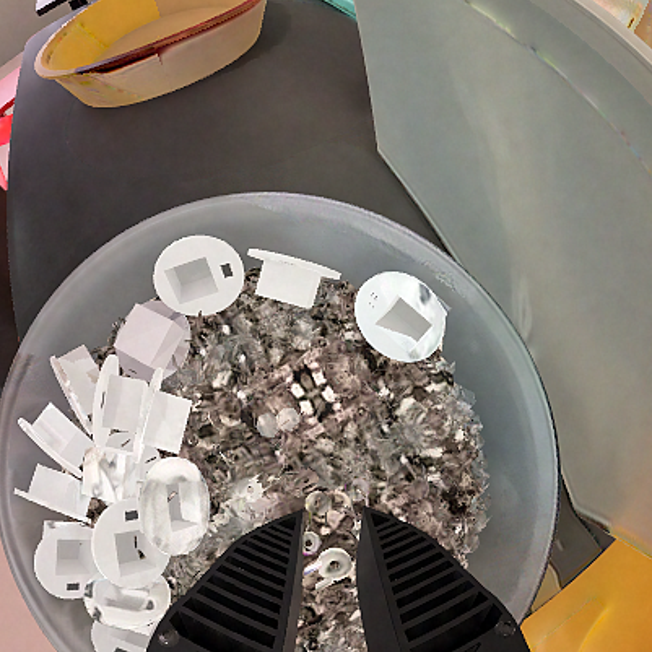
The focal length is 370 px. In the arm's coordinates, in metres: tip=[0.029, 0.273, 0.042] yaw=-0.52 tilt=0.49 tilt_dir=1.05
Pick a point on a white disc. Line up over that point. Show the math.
White disc: at (410, 335)
Where the gripper would land: (326, 515)
Error right in the picture ≈ 0.034 m
Error up in the picture ≈ 0.070 m
Picture right, in the arm's axes = (cos(yaw), sin(yaw)) = (cos(-0.52), sin(-0.52)) = (0.868, -0.497)
Picture up, in the arm's axes = (-sin(yaw), cos(yaw)) = (0.497, 0.868)
Move = error right × picture right + error up × picture up = 0.034 × (0.868, -0.497) + 0.070 × (0.497, 0.868) = (0.064, 0.044) m
Target = tip + move = (0.029, 0.273) + (0.064, 0.044) = (0.093, 0.317) m
Length of the move = √(0.064² + 0.044²) = 0.078 m
Lined up already (within 0.02 m)? 0.078 ≥ 0.02, so no
